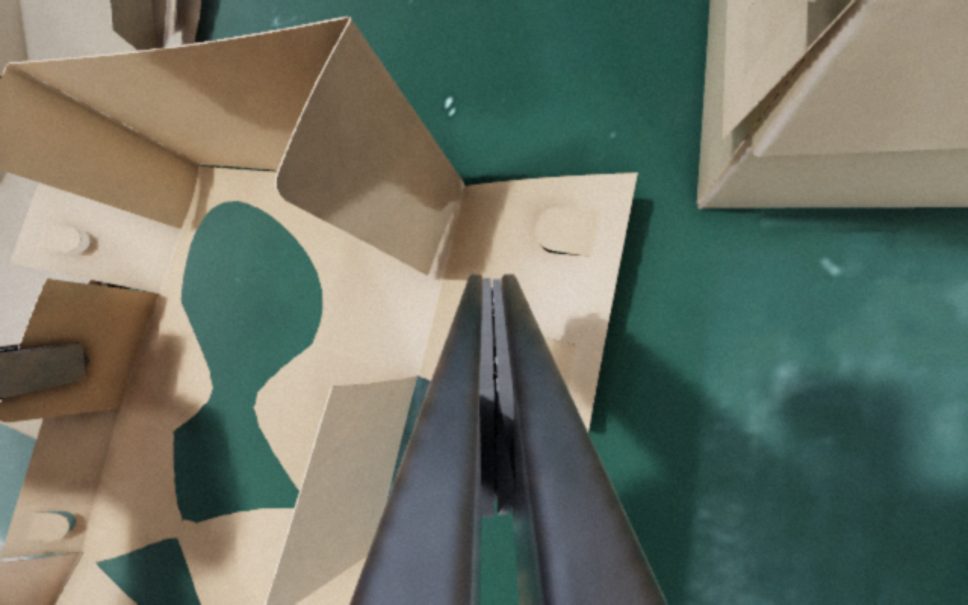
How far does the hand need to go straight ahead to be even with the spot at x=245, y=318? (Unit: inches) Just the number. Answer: 4.3
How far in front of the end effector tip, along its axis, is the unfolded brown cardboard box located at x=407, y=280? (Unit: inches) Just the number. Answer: 3.4
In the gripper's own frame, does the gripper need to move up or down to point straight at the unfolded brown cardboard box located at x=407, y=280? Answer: down
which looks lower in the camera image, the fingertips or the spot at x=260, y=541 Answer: The spot at x=260, y=541
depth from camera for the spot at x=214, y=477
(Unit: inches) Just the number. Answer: 8.0
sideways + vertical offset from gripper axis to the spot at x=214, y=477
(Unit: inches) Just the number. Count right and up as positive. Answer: -7.0, -5.7
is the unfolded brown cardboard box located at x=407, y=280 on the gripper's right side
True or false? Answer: False
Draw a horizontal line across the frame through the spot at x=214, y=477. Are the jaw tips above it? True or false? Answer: True
